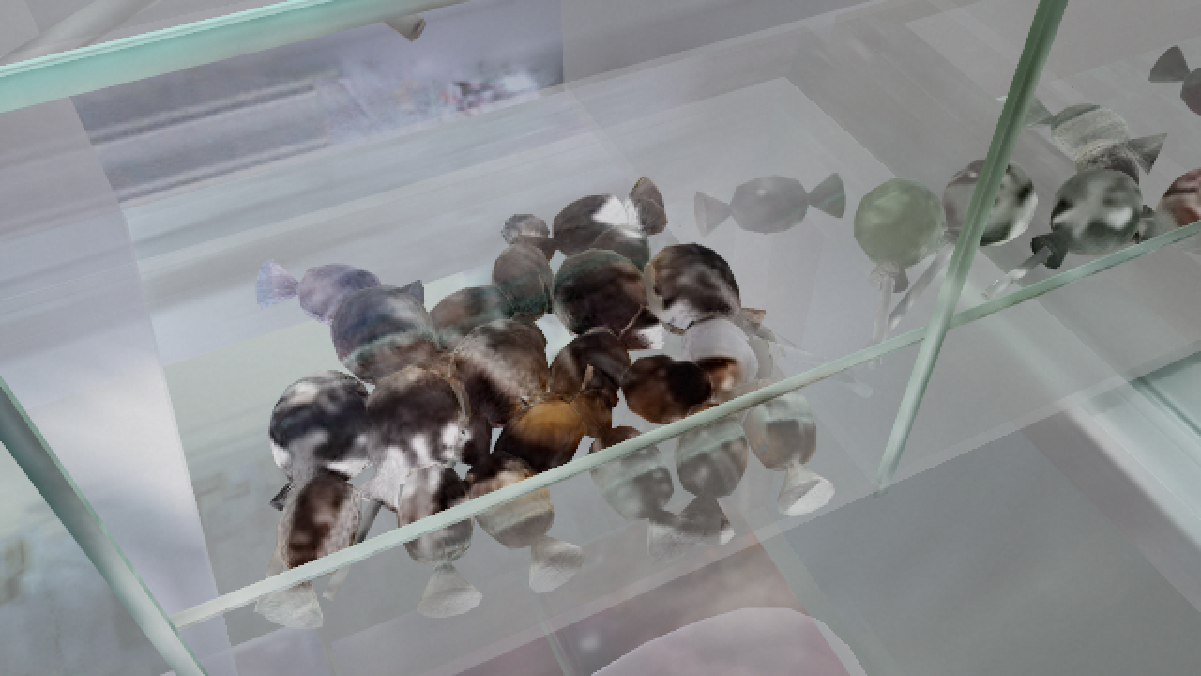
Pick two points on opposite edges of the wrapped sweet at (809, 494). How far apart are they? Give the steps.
Real size ~ 1.0 cm
Edges: (790, 502), (832, 487)
Size in pixels = sqrt((832 - 790)**2 + (502 - 487)**2) = 45 px
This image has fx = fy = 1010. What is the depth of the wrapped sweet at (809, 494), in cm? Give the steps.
Depth = focal length * real size / size in pixels = 1010 * 1.0 / 45 = 22.4 cm
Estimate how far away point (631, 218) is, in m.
0.29
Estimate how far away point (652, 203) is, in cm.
28.7
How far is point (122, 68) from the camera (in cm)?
9.4
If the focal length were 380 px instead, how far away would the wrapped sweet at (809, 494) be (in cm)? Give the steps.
Depth = focal length * real size / size in pixels = 380 * 1.0 / 45 = 8.4 cm
